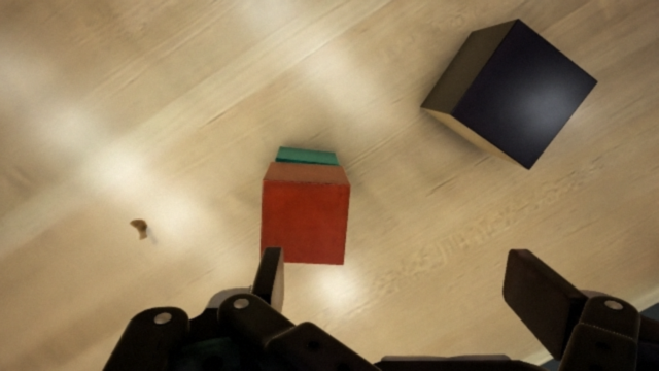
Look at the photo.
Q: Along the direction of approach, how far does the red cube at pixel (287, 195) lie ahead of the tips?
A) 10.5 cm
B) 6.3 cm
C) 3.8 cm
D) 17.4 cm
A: B
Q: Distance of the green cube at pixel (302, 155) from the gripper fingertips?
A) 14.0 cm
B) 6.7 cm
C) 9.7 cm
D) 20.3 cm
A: A
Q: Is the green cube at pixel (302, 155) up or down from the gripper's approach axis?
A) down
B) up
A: B
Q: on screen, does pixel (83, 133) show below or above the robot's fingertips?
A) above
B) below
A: A
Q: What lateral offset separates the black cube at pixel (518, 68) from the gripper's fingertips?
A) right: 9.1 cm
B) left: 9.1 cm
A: A
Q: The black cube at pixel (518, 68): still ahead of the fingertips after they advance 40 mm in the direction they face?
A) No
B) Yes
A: B
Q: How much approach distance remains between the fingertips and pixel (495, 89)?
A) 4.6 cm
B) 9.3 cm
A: B
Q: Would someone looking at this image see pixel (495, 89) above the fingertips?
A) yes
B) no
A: A
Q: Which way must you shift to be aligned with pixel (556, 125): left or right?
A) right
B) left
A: A
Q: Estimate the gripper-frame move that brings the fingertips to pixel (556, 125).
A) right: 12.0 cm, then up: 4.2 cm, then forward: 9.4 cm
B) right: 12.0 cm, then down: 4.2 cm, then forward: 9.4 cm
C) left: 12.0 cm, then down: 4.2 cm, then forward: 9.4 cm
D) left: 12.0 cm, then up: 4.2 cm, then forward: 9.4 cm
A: A
